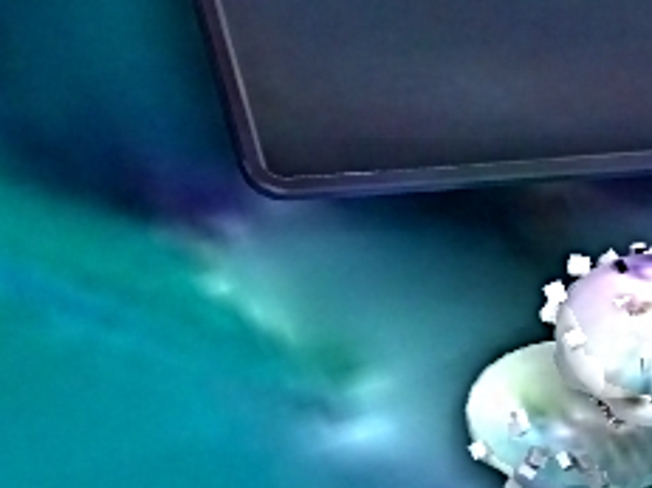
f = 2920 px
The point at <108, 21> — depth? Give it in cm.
about 87.5 centimeters

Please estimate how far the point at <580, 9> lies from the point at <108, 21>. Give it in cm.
about 15.3 centimeters

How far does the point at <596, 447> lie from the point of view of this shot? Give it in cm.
about 83.4 centimeters

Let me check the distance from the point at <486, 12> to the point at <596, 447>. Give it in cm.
about 15.4 centimeters

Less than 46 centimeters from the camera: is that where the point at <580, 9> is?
no

